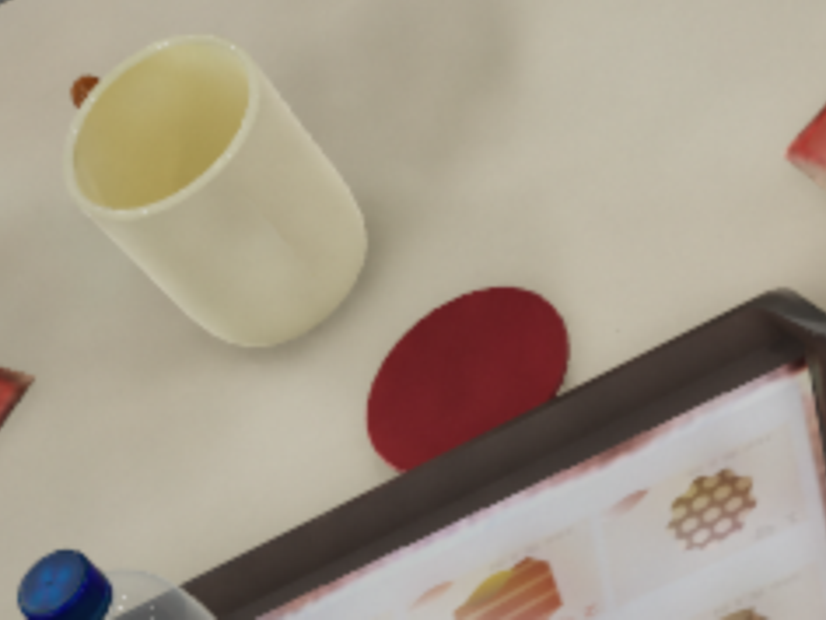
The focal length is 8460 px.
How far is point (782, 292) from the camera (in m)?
3.263
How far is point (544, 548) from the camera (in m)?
3.256
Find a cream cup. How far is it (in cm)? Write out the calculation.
Location: (222, 131)
Edges: (107, 73), (337, 304)
Span in pixels = √((337 − 107)² + (304 − 73)²) = 326 px
Real span ≈ 13.0 cm
Depth = focal length × real span / span in pixels = 8460 × 13.0 / 326 = 337.4 cm
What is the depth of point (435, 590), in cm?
326.8
